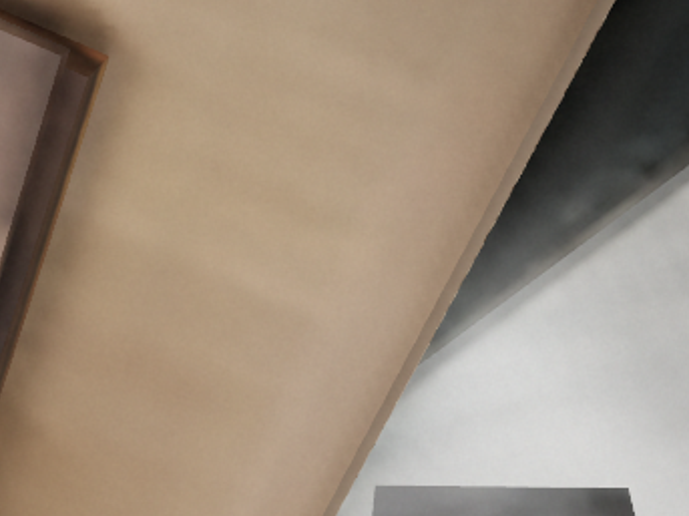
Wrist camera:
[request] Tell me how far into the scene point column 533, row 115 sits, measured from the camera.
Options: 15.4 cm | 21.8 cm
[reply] 21.8 cm
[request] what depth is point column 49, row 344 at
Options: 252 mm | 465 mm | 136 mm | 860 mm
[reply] 252 mm
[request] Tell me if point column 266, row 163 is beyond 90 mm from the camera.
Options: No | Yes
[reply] Yes
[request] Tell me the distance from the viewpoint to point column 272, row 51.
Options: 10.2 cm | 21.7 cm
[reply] 21.7 cm
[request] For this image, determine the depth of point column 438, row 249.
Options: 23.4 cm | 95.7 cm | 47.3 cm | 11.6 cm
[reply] 23.4 cm
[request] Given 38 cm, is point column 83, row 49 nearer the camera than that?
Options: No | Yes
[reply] Yes
